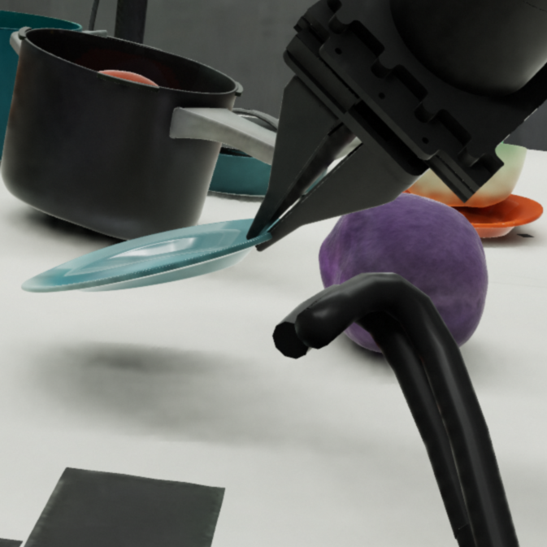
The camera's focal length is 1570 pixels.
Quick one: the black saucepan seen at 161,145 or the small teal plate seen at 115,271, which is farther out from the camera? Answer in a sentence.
In this photo, of the small teal plate seen at 115,271 and the black saucepan seen at 161,145, the more distant one is the black saucepan.

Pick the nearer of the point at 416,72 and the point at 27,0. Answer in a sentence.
Comparing how far the point at 416,72 and the point at 27,0 are from the camera, the nearer is the point at 416,72.

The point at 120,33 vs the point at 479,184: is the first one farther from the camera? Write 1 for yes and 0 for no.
1

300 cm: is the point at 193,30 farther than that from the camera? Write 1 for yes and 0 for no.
0

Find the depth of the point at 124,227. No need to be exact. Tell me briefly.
The scene depth at the point at 124,227 is 78 cm.

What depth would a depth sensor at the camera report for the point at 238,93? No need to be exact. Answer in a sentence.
Seen from the camera, the point at 238,93 lies at a depth of 80 cm.

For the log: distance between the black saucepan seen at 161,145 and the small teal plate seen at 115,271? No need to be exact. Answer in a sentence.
As the crow flies, the black saucepan seen at 161,145 to the small teal plate seen at 115,271 is 18 cm.

